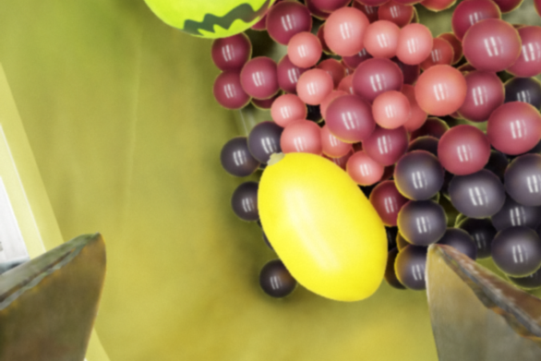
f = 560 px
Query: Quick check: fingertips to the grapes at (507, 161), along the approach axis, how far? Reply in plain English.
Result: Counting only the direction the gripper points, the grapes at (507, 161) are ahead of the jaw tips by 3.5 inches.
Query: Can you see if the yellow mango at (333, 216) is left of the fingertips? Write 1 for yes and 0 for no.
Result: 0
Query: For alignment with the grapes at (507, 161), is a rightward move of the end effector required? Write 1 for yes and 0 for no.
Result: 1
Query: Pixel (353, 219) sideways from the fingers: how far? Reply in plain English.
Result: Relative to the jaws, the side-to-side position of pixel (353, 219) is 1.3 inches to the right.
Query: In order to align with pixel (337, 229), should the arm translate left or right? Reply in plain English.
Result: Pixel (337, 229) is positioned to the gripper's right.
